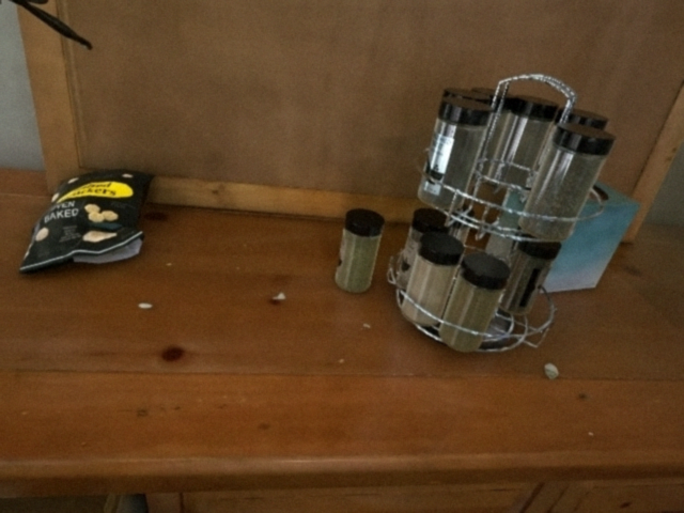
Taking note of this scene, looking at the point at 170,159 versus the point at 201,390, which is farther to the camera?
the point at 170,159

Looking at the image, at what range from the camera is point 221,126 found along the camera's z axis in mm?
581

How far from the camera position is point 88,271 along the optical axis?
473 millimetres

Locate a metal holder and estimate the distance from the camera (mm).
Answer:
[563,84], 372 mm

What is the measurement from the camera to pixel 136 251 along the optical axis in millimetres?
507

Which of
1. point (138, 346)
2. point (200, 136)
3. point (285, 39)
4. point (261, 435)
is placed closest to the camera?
point (261, 435)

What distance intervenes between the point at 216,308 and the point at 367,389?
0.18 m

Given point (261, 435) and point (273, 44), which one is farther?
point (273, 44)

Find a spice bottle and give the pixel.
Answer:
(355, 257)

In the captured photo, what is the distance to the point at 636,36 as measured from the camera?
588 mm

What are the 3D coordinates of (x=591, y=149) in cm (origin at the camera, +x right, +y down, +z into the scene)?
(18.7, -8.1, 32.5)

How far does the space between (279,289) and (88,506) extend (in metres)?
0.34

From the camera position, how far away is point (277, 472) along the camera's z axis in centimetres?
32.5

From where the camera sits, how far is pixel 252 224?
0.61 metres

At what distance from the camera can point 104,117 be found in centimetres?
55.9

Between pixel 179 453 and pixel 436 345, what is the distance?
0.26 meters

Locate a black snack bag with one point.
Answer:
[78,213]

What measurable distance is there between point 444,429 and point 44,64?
604 mm

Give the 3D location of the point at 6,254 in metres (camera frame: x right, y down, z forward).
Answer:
(-0.369, -0.002, 0.477)

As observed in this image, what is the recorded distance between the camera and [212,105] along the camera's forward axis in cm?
56.7
